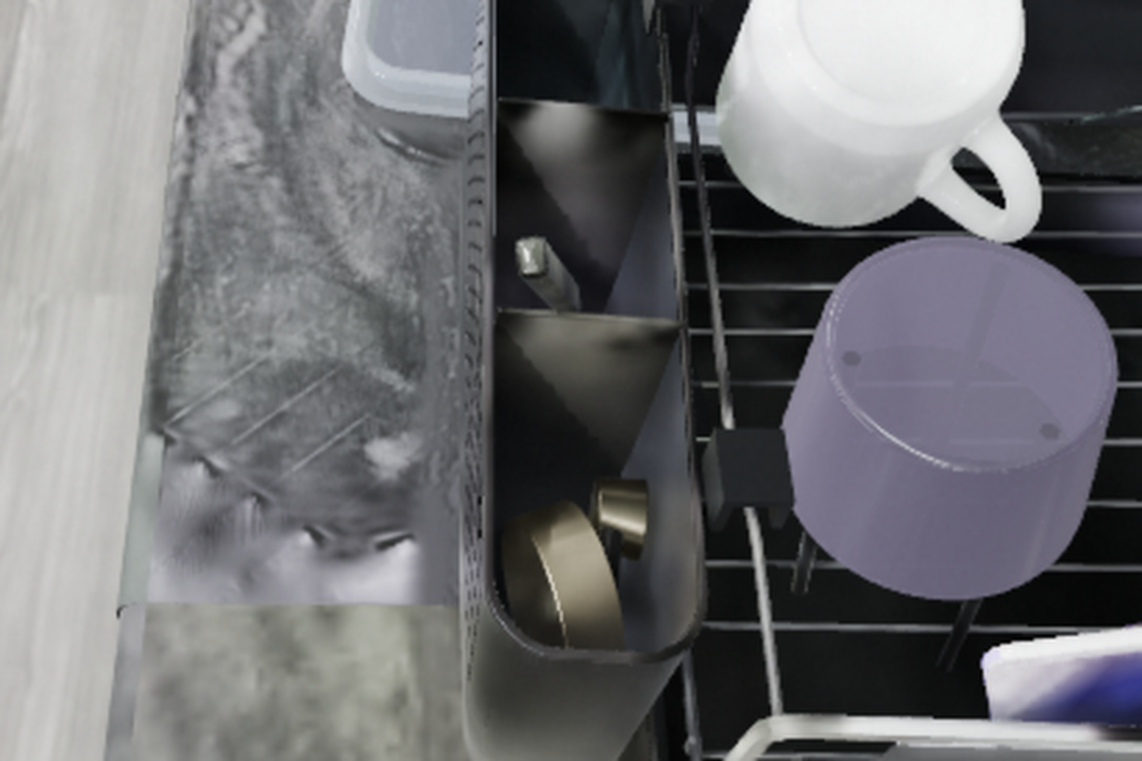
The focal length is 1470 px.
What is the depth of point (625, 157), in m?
0.443
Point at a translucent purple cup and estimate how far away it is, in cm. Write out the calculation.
Pixel: (962, 436)
Edges: (891, 590), (1006, 245)
Span in pixels = √((1006 − 891)² + (590 − 245)²) = 364 px
Physical span ≈ 9.1 cm
Depth = focal length × physical span ÷ span in pixels = 1470 × 9.1 ÷ 364 = 36.8 cm
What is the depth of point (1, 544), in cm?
143.7
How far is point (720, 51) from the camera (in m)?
0.537
